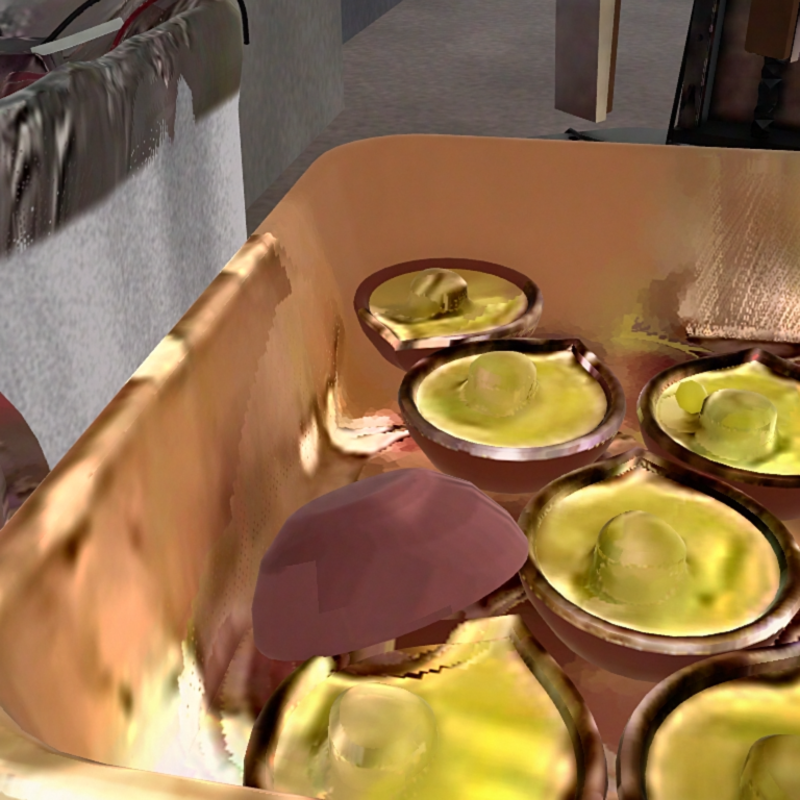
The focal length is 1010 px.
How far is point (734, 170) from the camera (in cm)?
37.9
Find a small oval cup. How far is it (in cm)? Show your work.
Location: (513, 411)
Edges: (404, 421), (625, 410)
Size in the image = √((625 - 404)² + (421 - 410)²) = 221 px
Real size ≈ 6.6 cm
Depth = focal length × real size / size in the image = 1010 × 6.6 / 221 = 30.2 cm
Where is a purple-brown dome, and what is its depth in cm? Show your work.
Location: (422, 538)
Edges: (252, 606), (505, 510)
Size in the image = √((505 - 252)² + (606 - 510)²) = 271 px
Real size ≈ 6.2 cm
Depth = focal length × real size / size in the image = 1010 × 6.2 / 271 = 23.1 cm
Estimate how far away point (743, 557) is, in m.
0.247
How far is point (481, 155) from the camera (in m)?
0.395
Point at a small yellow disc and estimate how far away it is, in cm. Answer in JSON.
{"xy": [694, 395], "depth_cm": 29.8}
